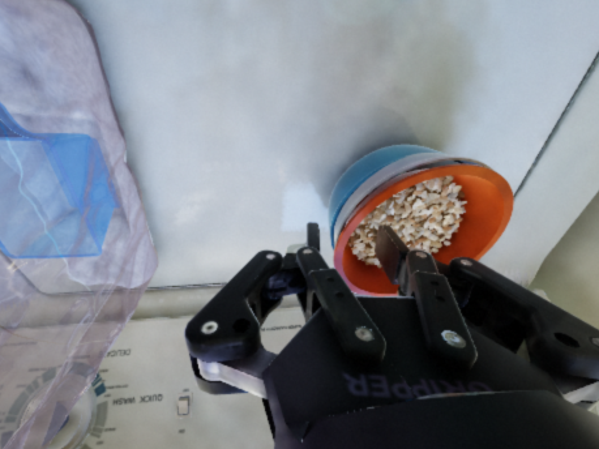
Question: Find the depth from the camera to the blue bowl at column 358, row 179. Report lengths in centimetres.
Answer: 17.4 centimetres.

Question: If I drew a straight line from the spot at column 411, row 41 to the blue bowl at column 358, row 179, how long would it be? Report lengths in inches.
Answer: 3.6 inches.

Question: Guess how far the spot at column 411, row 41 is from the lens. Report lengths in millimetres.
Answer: 165 millimetres.

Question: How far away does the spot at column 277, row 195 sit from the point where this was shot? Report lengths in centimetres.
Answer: 21.7 centimetres.

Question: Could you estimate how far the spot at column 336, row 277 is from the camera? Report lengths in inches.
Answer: 3.9 inches.

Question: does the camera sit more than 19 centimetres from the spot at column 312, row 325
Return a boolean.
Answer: False

